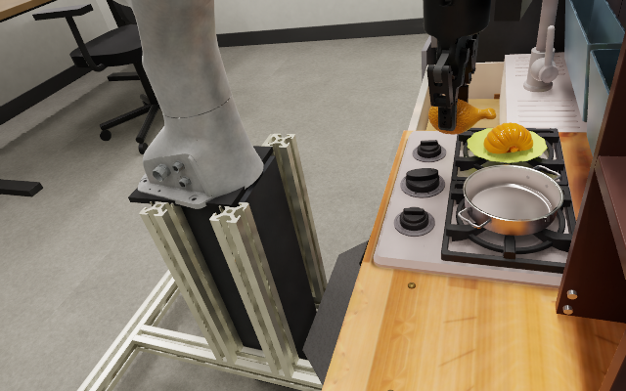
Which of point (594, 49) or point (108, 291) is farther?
point (108, 291)

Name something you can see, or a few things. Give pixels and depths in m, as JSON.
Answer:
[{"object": "orange pumpkin", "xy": [514, 135], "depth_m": 0.597}, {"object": "silver metal pot", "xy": [514, 211], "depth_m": 0.523}, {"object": "orange brown chicken drumstick", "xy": [464, 121], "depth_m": 0.571}, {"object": "knob", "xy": [415, 219], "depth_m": 0.553}, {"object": "tap lever", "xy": [552, 70], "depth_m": 0.764}]

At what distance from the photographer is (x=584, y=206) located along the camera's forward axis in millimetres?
363

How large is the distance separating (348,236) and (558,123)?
2.649ft

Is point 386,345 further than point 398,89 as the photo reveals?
No

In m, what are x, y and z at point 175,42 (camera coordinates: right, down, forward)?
(-0.176, -0.196, 0.557)

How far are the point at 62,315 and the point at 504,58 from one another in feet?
4.782

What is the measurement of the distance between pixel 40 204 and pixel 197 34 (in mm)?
1758

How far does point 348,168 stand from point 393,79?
842mm

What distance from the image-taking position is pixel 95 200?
188.5 centimetres

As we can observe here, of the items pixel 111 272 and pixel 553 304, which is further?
pixel 111 272

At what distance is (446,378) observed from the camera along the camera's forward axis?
41.3cm

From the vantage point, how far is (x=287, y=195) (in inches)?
34.88

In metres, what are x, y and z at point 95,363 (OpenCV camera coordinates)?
(-0.602, 0.464, 1.204)

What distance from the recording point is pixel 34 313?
1.400 metres

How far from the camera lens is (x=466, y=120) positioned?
1.874ft

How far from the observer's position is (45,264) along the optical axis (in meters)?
1.592

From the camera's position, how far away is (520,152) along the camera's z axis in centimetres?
61.5
